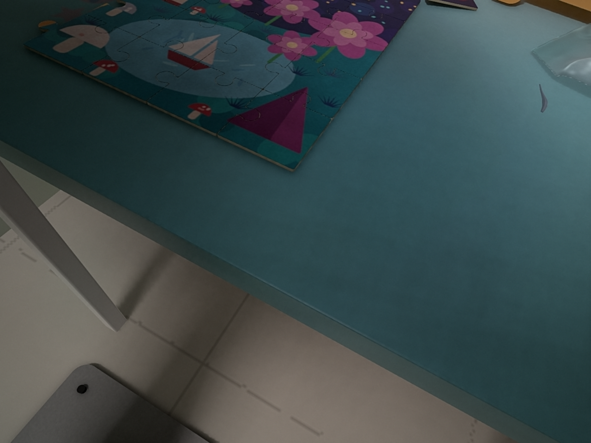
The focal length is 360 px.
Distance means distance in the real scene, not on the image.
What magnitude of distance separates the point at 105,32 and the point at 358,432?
0.829 m

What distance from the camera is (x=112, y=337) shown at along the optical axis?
0.824 meters

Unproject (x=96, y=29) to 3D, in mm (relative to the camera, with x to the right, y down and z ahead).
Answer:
(-124, -120, 222)

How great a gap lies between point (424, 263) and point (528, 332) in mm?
46

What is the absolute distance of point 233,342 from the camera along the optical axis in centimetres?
84.7

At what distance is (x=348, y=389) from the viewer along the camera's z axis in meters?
0.815

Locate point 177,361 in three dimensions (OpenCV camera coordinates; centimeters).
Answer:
(-26.8, 31.6, 81.0)

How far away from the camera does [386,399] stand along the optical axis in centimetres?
81.2

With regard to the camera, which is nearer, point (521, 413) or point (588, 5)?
point (521, 413)

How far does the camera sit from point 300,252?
150mm

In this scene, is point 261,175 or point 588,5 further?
point 588,5

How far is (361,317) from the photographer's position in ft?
0.447

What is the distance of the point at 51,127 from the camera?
0.573 ft

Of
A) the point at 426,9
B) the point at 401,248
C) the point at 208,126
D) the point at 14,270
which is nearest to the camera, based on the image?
the point at 401,248

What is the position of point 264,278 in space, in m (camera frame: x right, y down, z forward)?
(-0.012, 0.023, 0.141)

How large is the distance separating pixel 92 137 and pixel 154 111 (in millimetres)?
33

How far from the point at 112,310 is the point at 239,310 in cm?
28.5

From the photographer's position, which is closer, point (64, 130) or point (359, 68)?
point (64, 130)

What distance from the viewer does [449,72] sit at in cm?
24.4

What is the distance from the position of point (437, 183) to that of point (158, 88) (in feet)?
0.517

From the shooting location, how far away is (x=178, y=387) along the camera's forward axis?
780 millimetres

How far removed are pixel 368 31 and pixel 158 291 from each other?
2.674ft

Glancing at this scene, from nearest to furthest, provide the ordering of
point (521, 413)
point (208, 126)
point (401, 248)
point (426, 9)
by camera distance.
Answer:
point (521, 413)
point (401, 248)
point (208, 126)
point (426, 9)
